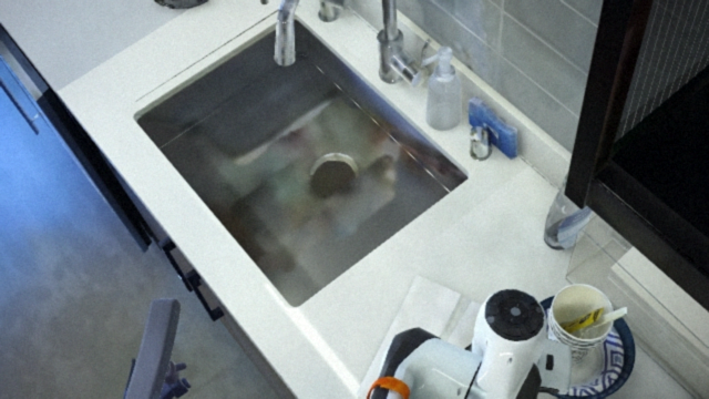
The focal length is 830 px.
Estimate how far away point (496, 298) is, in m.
0.963
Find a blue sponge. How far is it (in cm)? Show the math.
Location: (509, 140)
Endpoints: (468, 105), (517, 147)
Apparent span = √((517 - 468)² + (147 - 105)²) = 65 px
Physical span ≈ 12.0 cm
Depth = focal length × physical span / apparent span = 830 × 12.0 / 65 = 153.2 cm
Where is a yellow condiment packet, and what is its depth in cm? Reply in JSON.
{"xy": [573, 328], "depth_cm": 123.5}
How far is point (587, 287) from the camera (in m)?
1.211
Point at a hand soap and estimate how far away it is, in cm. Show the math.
Location: (437, 106)
Endpoints: (427, 89), (460, 87)
Apparent span = √((460 - 427)² + (89 - 87)²) = 33 px
Physical span ≈ 5.9 cm
Depth = focal length × physical span / apparent span = 830 × 5.9 / 33 = 148.4 cm
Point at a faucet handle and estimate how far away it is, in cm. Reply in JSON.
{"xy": [411, 74], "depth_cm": 155.6}
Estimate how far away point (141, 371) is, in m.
1.064
